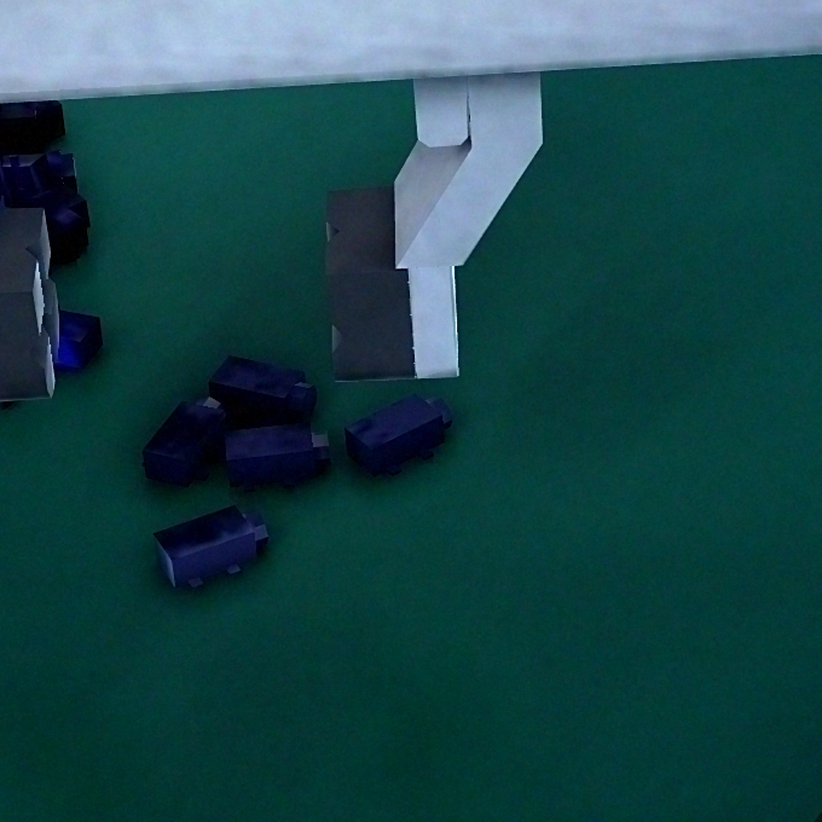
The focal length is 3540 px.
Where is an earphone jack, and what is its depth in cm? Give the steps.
Pixel: (203, 559)
Endpoints: (160, 565), (265, 529)
Size in the image = √((265 − 160)² + (565 − 529)²) = 111 px
Actual size ≈ 1.4 cm
Distance from the camera = focal length × actual size ÷ size in the image = 3540 × 1.4 ÷ 111 = 44.6 cm
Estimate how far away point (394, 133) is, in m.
0.510
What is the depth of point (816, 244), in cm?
47.6
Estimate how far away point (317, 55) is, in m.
0.375
